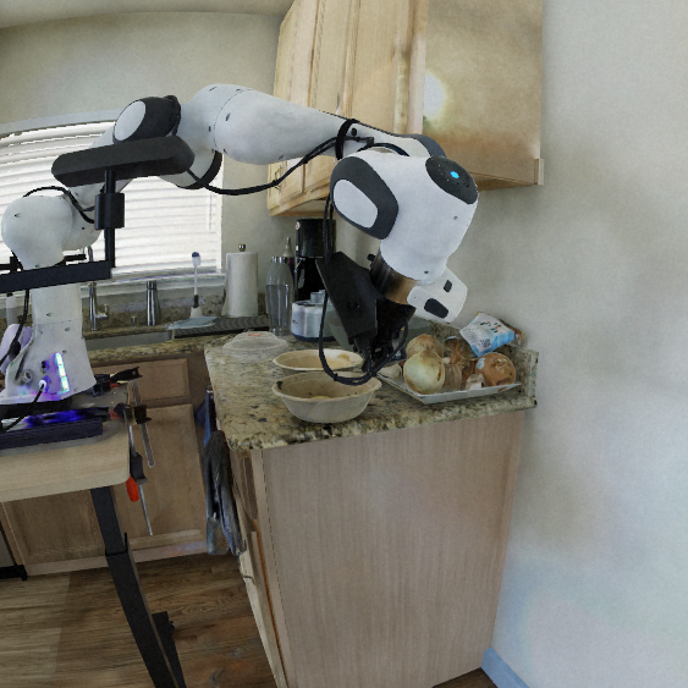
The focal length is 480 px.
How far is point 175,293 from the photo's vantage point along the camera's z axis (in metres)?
2.186

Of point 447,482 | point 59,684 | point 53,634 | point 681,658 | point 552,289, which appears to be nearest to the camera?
point 681,658

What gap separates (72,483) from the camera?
2.057 ft

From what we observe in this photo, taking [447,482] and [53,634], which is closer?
[447,482]

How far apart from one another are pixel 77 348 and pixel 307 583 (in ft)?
2.242

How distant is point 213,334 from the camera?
1.785 meters

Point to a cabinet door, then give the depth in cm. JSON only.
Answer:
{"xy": [374, 4], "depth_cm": 97.0}

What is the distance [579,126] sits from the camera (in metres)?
0.823

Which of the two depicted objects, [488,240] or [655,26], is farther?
[488,240]

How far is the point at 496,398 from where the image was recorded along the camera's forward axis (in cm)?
99.5

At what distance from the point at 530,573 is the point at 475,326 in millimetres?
630

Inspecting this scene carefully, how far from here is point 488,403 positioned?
3.183ft

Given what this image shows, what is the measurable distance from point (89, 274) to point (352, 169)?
0.308 m

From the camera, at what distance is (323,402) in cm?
81.6

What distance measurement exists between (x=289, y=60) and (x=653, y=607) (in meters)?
2.197

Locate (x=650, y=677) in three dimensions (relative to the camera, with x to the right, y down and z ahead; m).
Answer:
(0.586, 0.661, 0.646)

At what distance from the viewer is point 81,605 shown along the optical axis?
4.919 feet

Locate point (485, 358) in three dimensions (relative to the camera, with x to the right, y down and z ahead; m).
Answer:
(0.306, 0.030, 1.011)
